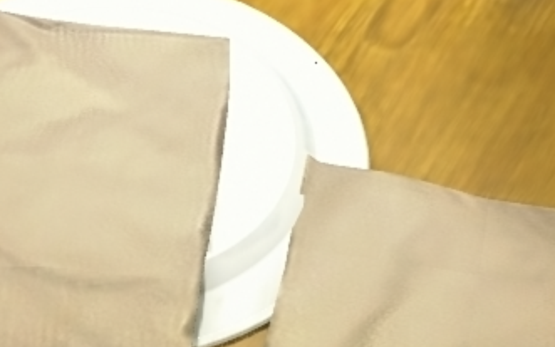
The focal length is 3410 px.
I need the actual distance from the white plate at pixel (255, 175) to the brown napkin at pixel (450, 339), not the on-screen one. 0.10 metres
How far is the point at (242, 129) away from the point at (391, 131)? 0.06 metres
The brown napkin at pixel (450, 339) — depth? 1.20 metres
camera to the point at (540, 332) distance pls 1.20 metres
